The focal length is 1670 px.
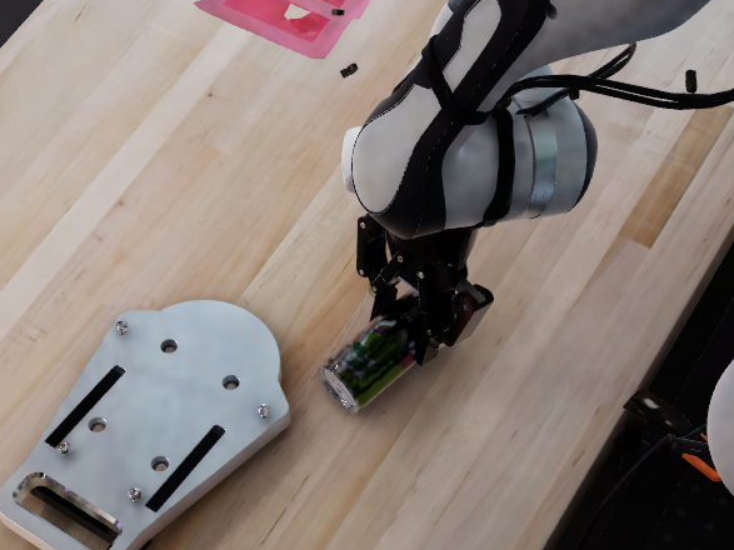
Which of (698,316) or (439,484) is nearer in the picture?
(439,484)

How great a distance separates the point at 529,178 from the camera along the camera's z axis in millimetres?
1204

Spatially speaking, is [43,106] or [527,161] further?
[43,106]

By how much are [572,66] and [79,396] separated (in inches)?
23.29

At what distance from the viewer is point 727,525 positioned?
4.443 ft

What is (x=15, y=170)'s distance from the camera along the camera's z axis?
1644 mm

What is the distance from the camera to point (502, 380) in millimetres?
1482

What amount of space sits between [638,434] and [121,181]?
0.557 m

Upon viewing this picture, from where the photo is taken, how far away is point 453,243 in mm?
1365

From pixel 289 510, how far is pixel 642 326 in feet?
1.172

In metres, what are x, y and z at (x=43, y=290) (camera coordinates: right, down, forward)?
(-0.303, 0.015, 1.565)

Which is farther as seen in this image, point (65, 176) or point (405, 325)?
point (65, 176)

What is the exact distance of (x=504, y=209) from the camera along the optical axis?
1.208 metres

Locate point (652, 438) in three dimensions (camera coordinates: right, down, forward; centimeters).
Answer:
(38.5, 22.0, 225.7)

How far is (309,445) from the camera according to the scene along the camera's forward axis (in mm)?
1459

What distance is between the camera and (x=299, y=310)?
1.535 meters

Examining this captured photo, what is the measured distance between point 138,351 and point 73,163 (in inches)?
9.92
